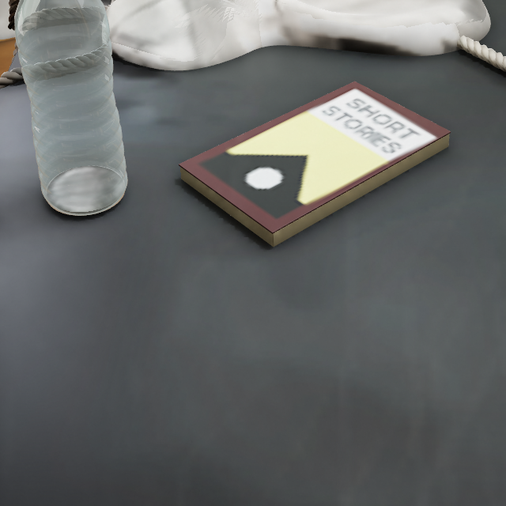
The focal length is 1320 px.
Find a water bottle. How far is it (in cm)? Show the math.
Location: (61, 123)
Opposite edges: (30, 110), (115, 100)
Span in the image = sqrt((115 - 30)^2 + (110 - 100)^2) = 86 px
Real span ≈ 5.8 cm
Distance = focal length * real span / span in the image = 1320 * 5.8 / 86 = 89.0 cm
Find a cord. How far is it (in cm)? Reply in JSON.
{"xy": [470, 48], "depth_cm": 109.7}
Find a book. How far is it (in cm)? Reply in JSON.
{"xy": [336, 129], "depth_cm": 100.1}
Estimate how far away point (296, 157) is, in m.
0.973
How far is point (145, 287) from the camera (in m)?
0.887
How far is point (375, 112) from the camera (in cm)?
101.6
